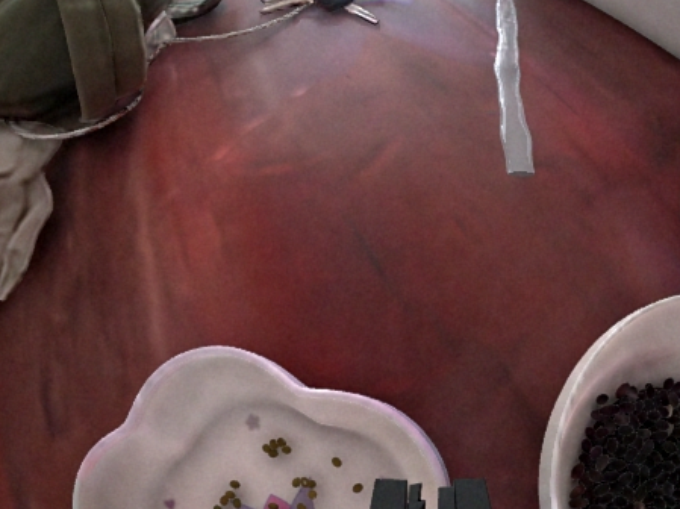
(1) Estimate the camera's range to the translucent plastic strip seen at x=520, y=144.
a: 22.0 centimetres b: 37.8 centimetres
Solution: a
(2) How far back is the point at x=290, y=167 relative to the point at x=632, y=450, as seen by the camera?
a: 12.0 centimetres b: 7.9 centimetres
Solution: a
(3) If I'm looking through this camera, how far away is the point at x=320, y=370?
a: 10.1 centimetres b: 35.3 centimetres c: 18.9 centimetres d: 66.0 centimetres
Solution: c
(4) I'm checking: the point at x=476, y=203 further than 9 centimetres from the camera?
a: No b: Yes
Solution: b
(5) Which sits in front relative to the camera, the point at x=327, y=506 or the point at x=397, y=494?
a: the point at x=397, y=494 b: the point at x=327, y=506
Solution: a
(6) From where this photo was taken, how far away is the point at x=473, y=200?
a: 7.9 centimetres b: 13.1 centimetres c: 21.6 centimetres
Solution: c
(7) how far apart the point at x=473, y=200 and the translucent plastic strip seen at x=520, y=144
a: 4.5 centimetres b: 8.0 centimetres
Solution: a
